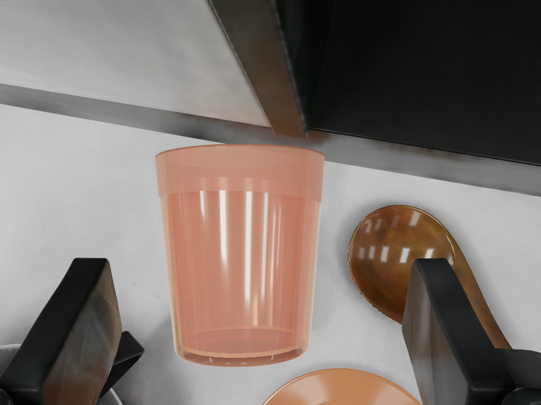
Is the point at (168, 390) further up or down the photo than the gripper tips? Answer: down
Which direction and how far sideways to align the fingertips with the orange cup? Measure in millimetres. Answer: left 3
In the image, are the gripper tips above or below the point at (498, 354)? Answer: above
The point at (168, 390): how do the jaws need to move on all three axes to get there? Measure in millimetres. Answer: left 50 / down 127 / forward 80
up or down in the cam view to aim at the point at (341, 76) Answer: up
